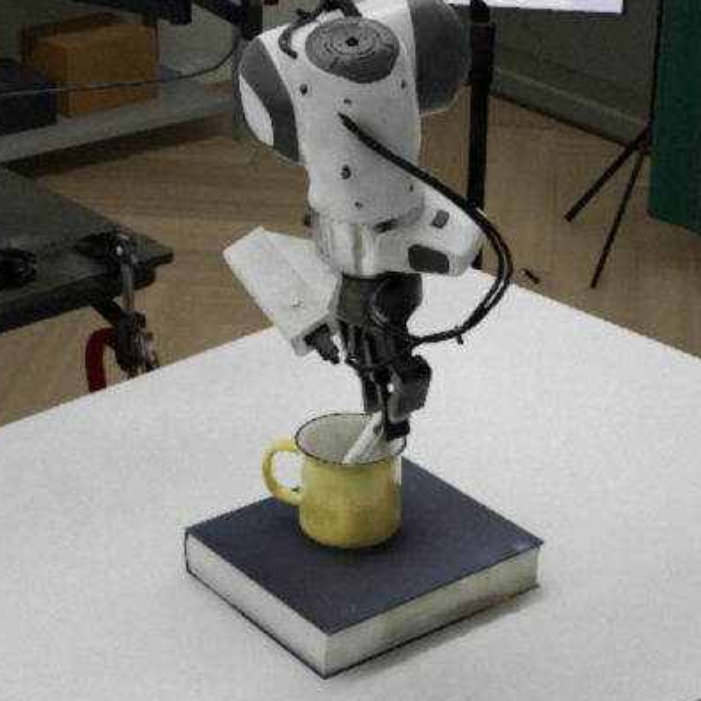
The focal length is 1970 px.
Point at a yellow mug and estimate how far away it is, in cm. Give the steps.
Pixel: (329, 476)
Edge pixels: (262, 472), (400, 484)
Size in the image = sqrt((400 - 262)**2 + (484 - 472)**2) = 139 px
Real size ~ 12.3 cm
Depth = focal length * real size / size in the image = 1970 * 12.3 / 139 = 174.3 cm
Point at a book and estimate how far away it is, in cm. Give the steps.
Pixel: (471, 561)
Edge pixels: (236, 610), (498, 514)
Size in the image = sqrt((498 - 236)**2 + (610 - 514)**2) = 279 px
Real size ~ 24.9 cm
Depth = focal length * real size / size in the image = 1970 * 24.9 / 279 = 175.8 cm
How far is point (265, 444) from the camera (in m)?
1.95
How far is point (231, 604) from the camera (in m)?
1.68
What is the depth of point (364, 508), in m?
1.67
